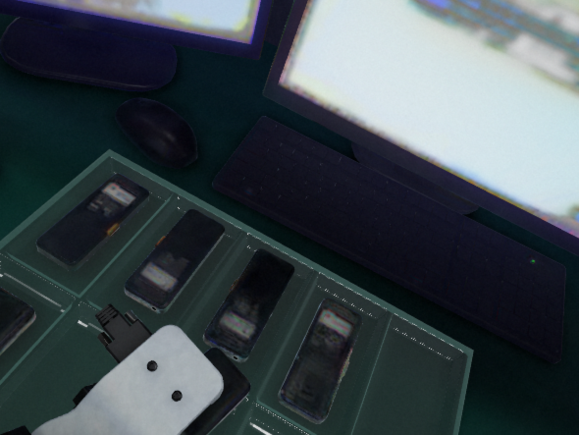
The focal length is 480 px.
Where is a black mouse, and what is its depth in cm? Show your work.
Pixel: (162, 122)
Opposite edges: (127, 100), (190, 163)
Apparent size = √((190 − 127)² + (163 − 100)²) = 89 px
Physical size ≈ 11.1 cm
Depth = focal length × physical size ÷ apparent size = 480 × 11.1 ÷ 89 = 59.9 cm
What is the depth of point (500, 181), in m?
0.533
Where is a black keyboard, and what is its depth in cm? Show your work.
Pixel: (279, 159)
Opposite edges: (236, 148), (563, 317)
Apparent size = √((563 − 236)² + (317 − 148)²) = 368 px
Physical size ≈ 43.1 cm
Depth = focal length × physical size ÷ apparent size = 480 × 43.1 ÷ 368 = 56.2 cm
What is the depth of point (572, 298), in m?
0.603
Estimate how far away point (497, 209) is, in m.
0.552
